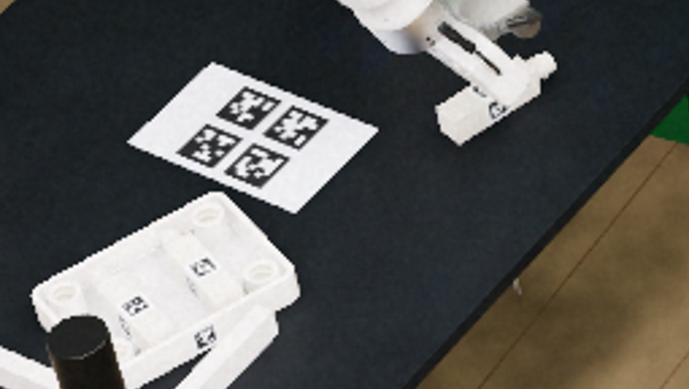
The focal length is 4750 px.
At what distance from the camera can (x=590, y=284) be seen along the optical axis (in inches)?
212.51

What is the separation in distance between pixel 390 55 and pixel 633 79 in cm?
24.9

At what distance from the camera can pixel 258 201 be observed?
4.49 m

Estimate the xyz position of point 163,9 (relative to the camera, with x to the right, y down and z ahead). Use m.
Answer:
(-0.180, -0.184, 4.728)

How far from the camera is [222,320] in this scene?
14.260 feet

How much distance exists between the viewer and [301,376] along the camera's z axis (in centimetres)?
430.9

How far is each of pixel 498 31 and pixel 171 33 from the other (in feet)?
1.47

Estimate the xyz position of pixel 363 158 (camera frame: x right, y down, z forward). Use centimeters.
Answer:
(1.8, -3.5, 451.2)

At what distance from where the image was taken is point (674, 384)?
5.26 meters

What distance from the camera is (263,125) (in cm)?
457.2

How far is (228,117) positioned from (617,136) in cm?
38.9

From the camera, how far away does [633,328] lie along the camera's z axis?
5334 millimetres

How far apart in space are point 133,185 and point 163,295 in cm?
17.1

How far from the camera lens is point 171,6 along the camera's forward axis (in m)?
4.73

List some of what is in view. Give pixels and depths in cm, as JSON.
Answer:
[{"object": "white sheet", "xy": [241, 155], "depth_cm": 454.6}]
